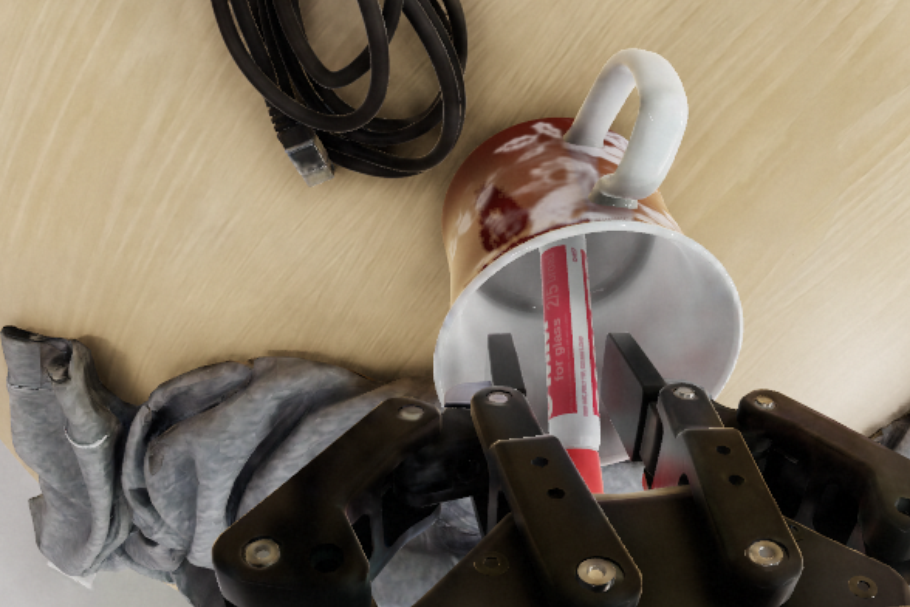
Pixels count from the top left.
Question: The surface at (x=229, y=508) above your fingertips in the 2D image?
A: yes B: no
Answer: B

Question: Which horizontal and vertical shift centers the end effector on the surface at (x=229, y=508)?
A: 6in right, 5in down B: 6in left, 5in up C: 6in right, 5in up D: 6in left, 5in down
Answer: D

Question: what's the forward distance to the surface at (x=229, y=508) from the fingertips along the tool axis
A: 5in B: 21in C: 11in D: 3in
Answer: D

